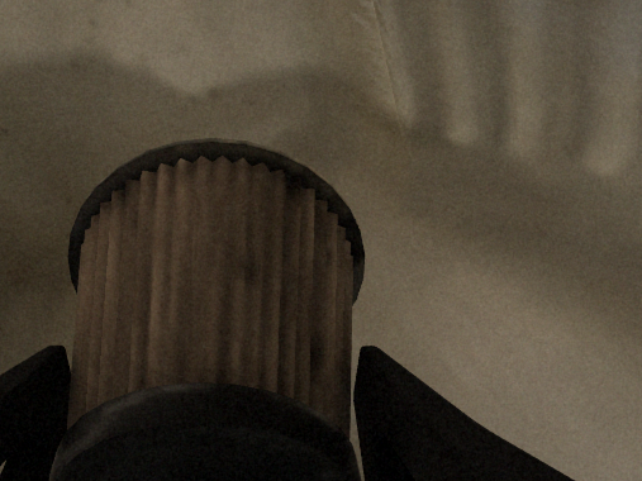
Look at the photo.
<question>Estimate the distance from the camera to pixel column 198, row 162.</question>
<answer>103 millimeters</answer>
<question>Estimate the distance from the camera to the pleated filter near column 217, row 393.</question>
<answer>66 millimeters</answer>
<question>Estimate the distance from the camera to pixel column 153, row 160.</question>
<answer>102 millimeters</answer>
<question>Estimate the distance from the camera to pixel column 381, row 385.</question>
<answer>85 millimeters</answer>
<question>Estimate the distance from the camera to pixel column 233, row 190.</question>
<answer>99 millimeters</answer>
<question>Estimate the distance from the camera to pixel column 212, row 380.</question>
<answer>69 millimeters</answer>
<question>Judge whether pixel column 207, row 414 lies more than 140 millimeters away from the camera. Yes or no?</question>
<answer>No</answer>
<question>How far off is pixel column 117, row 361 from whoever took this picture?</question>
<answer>73 millimeters</answer>
